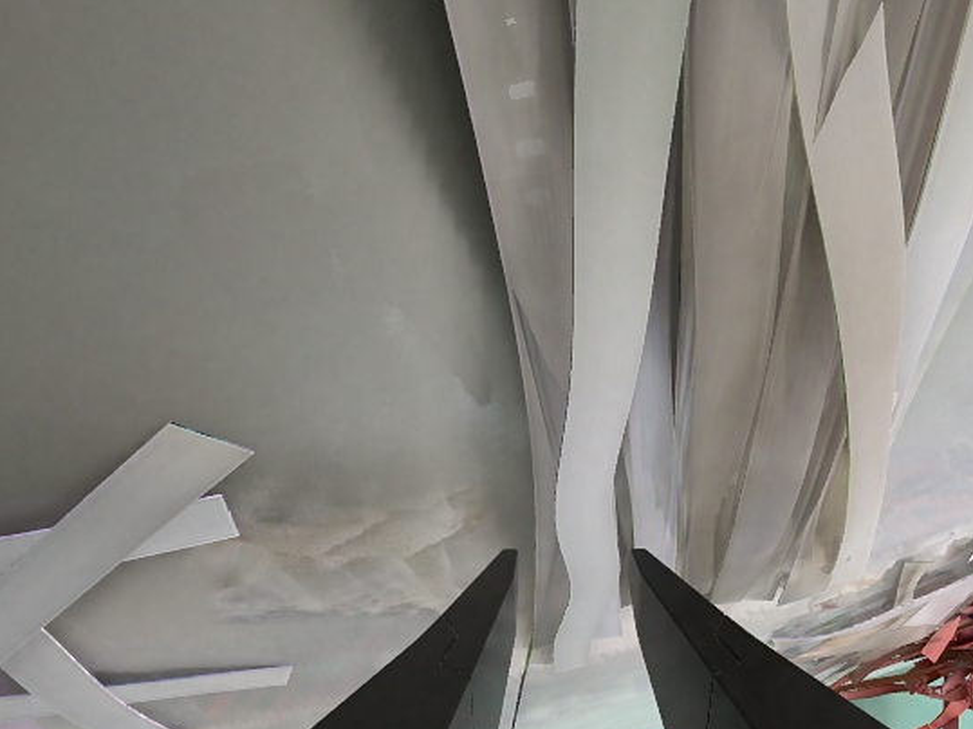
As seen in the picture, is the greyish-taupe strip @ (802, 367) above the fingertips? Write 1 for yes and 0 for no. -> 1
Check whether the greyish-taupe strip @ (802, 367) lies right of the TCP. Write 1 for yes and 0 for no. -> 1
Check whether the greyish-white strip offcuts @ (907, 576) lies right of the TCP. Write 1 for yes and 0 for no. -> 1
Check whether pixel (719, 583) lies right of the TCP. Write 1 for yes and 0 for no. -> 1
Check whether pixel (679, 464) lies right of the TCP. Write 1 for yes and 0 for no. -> 1
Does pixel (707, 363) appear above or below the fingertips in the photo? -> Above
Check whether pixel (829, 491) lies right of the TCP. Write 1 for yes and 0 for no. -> 1
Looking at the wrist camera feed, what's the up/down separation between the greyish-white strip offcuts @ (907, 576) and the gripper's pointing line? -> Down by 0.116 meters
